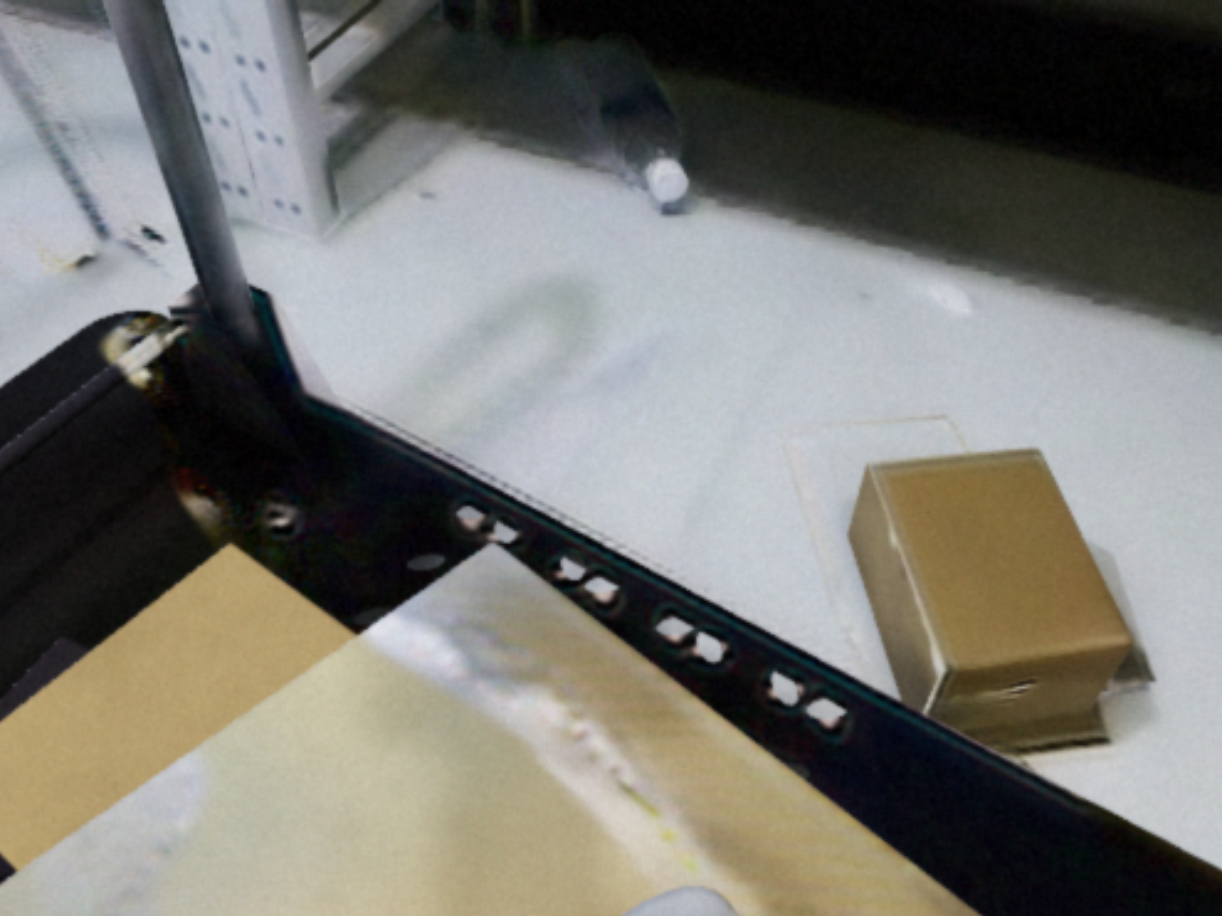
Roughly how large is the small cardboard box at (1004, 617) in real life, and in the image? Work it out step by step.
Real span ~ 16.3 cm
Edge pixels: (950, 454), (1038, 718)
Span in pixels = sqrt((1038 - 950)**2 + (718 - 454)**2) = 278 px
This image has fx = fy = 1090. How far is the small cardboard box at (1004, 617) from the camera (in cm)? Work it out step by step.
Depth = focal length * real span / span in pixels = 1090 * 16.3 / 278 = 63.9 cm
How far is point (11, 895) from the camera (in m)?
0.13
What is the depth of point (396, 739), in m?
0.14
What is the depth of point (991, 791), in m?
0.48
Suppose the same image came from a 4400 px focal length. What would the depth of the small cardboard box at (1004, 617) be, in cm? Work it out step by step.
Depth = focal length * real span / span in pixels = 4400 * 16.3 / 278 = 258.0 cm
